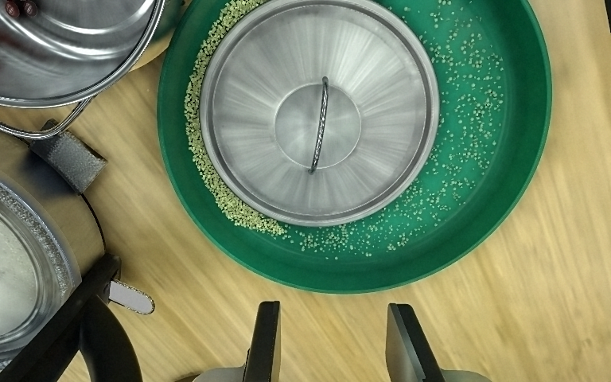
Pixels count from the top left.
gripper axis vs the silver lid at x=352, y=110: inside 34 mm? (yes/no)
No.
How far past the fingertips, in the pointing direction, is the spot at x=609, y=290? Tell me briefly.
120 mm more.
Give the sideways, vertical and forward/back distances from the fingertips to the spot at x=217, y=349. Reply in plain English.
Roughly 72 mm to the left, 109 mm down and 136 mm forward.
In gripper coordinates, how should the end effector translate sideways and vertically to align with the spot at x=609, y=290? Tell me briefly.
Move 188 mm to the right and 54 mm down.
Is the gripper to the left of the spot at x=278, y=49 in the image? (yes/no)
No.
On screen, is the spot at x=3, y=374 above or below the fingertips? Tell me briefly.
In the camera image, the spot at x=3, y=374 is below the fingertips.
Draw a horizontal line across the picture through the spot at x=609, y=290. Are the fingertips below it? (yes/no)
Yes.
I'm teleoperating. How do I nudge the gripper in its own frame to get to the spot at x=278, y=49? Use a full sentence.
The gripper should go 22 mm to the left, 91 mm up and 86 mm forward.
